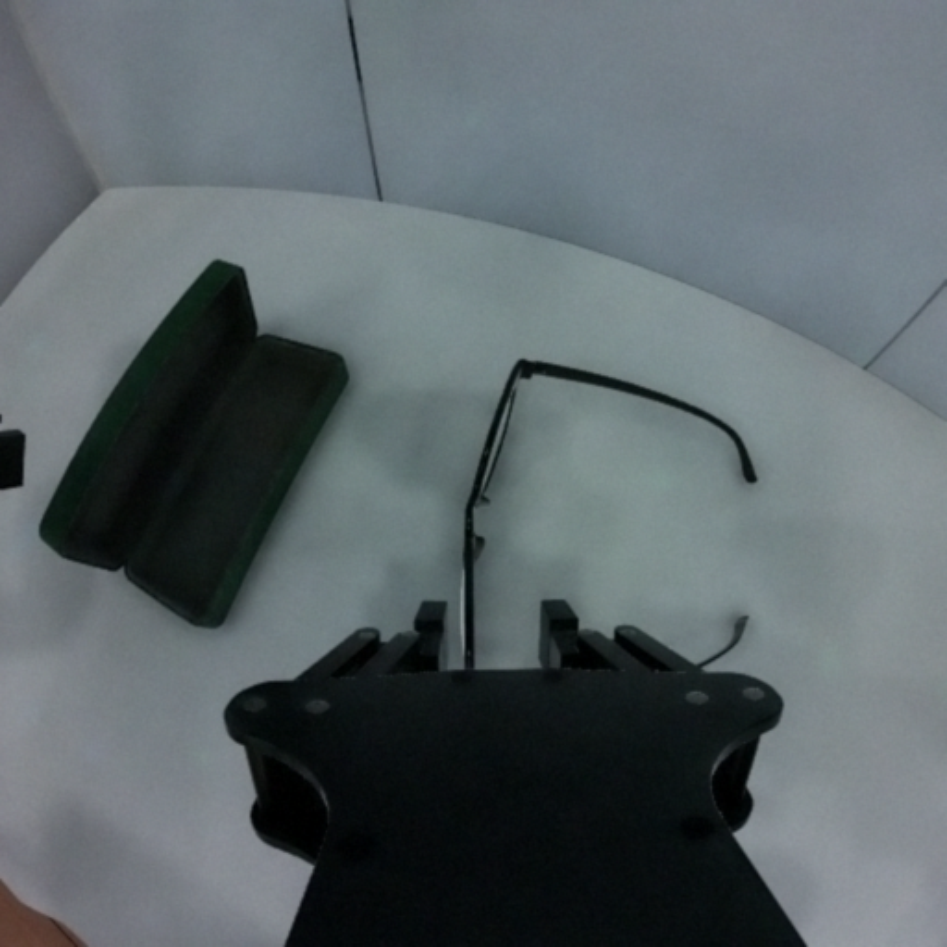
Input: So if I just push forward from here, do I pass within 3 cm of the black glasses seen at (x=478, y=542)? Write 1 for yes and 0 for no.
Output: 1
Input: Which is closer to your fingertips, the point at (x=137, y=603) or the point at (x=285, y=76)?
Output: closer: the point at (x=137, y=603)
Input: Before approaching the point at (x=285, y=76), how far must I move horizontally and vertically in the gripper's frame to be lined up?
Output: Move 14.2 cm left and 32.8 cm up.
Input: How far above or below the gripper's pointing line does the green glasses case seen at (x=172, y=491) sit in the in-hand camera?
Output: The green glasses case is 3.3 cm up.
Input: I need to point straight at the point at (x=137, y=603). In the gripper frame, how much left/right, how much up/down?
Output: Shift 18.9 cm left and 2.8 cm down.
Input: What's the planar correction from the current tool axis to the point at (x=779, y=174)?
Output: Shift 16.8 cm right and 21.3 cm up.
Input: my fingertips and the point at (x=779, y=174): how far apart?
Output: approx 28.0 cm
